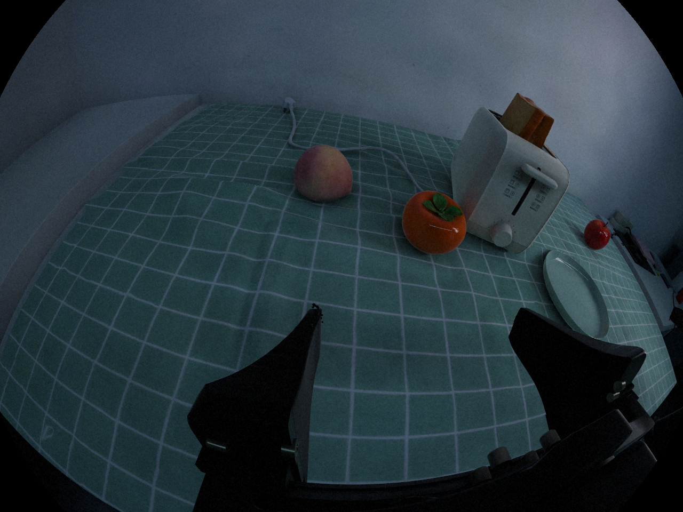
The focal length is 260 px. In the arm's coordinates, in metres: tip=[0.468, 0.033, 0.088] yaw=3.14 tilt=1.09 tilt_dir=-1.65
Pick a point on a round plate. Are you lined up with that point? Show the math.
Round plate: at (573, 289)
Spot straight below the gripper: (369, 383)
Offset right in the picture ≈ 0.378 m
Offset up in the picture ≈ 0.126 m
Picture right, in the arm's axes = (cos(yaw), sin(yaw)) = (cos(3.14), sin(3.14)) = (-1.000, 0.002)
Picture up, in the arm's axes = (-sin(yaw), cos(yaw)) = (-0.002, -1.000)
Move = offset right × picture right + offset up × picture up = 0.378 × (-1.000, 0.002) + 0.126 × (-0.002, -1.000) = (-0.378, -0.125) m
Target = tip + move = (0.468, 0.033) + (-0.378, -0.125) = (0.090, -0.092) m
Distance to move = √((-0.378)² + (-0.125)²) = 0.398 m
Lined up (within 0.02 m)? 0.398 ≥ 0.02, so no
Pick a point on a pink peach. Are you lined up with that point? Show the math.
Pink peach: at (322, 162)
Spot straight below the gripper: (369, 383)
Offset right in the picture ≈ -0.062 m
Offset up in the picture ≈ 0.223 m
Picture right, in the arm's axes = (cos(yaw), sin(yaw)) = (cos(3.14), sin(3.14)) = (-1.000, 0.002)
Picture up, in the arm's axes = (-sin(yaw), cos(yaw)) = (-0.002, -1.000)
Move = offset right × picture right + offset up × picture up = -0.062 × (-1.000, 0.002) + 0.223 × (-0.002, -1.000) = (0.062, -0.223) m
Target = tip + move = (0.468, 0.033) + (0.062, -0.223) = (0.530, -0.190) m
Distance to move = √(0.062² + (-0.223)²) = 0.231 m
Lined up (within 0.02 m)? 0.231 ≥ 0.02, so no
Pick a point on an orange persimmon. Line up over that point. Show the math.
Orange persimmon: at (428, 210)
Spot straight below the gripper: (369, 383)
Offset right in the picture ≈ 0.066 m
Offset up in the picture ≈ 0.178 m
Picture right, in the arm's axes = (cos(yaw), sin(yaw)) = (cos(3.14), sin(3.14)) = (-1.000, 0.002)
Picture up, in the arm's axes = (-sin(yaw), cos(yaw)) = (-0.002, -1.000)
Move = offset right × picture right + offset up × picture up = 0.066 × (-1.000, 0.002) + 0.178 × (-0.002, -1.000) = (-0.066, -0.178) m
Target = tip + move = (0.468, 0.033) + (-0.066, -0.178) = (0.402, -0.145) m
Distance to move = √((-0.066)² + (-0.178)²) = 0.190 m
Lined up already (within 0.02 m)? 0.190 ≥ 0.02, so no
